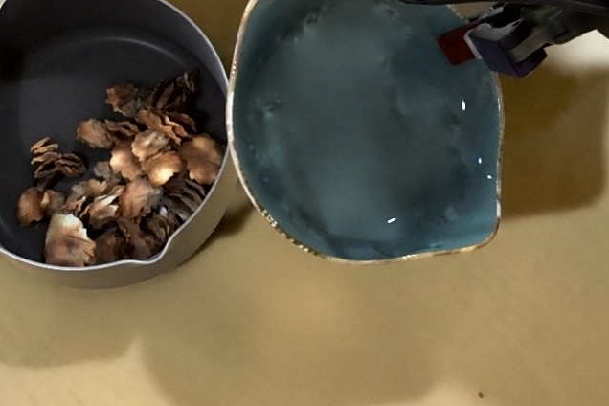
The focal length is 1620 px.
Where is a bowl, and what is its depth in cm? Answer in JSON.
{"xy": [412, 178], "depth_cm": 105.1}
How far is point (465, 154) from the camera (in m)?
1.055
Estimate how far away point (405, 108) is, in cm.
104.9
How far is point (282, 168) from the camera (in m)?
1.026
